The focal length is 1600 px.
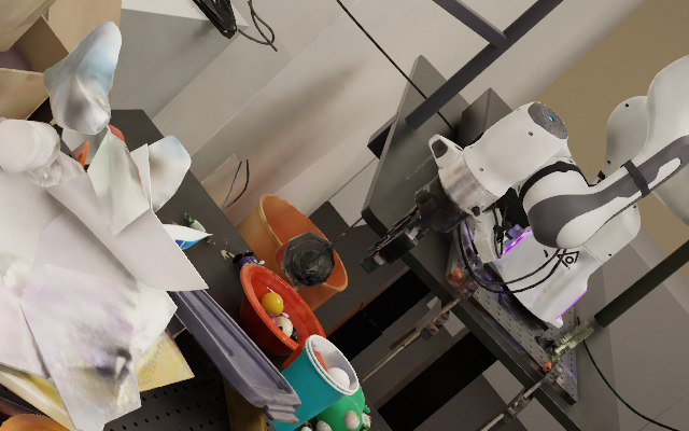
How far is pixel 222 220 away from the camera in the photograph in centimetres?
255.5

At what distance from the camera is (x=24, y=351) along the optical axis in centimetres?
144.2

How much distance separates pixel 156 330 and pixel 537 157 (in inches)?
31.32

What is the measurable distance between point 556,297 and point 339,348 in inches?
38.25

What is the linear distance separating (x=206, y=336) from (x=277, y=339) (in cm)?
58.4

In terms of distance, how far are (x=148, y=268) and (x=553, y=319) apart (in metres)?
1.233

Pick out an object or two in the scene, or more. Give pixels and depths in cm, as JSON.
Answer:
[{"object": "white papers", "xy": [80, 270], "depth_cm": 160.7}, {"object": "plastic lid", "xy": [218, 323], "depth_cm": 195.6}]

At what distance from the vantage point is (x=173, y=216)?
241.5cm

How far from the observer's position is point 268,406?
1776mm

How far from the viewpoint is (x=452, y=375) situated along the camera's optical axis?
2.686 metres

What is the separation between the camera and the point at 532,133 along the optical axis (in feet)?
7.345

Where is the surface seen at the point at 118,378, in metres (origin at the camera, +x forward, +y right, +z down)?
(1.531, -0.215, 0.156)

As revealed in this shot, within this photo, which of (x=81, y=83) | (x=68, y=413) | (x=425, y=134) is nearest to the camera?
(x=68, y=413)

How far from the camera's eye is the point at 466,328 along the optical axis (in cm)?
269.6

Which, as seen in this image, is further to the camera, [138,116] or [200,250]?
[138,116]

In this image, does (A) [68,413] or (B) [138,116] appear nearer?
(A) [68,413]

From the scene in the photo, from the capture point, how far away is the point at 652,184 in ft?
7.496

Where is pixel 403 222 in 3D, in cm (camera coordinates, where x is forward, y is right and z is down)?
(234.2, 8.6, 1.0)
